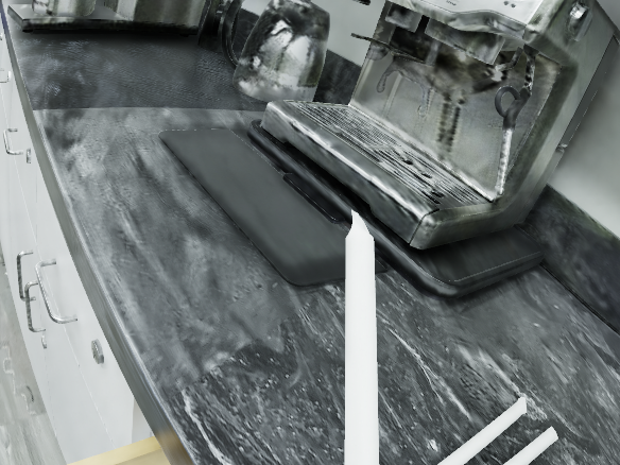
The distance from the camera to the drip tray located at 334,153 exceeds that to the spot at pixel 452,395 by eighteen centimetres.
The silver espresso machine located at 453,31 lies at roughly forty-four centimetres from the camera.
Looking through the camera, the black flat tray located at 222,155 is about fifty-nine centimetres away.
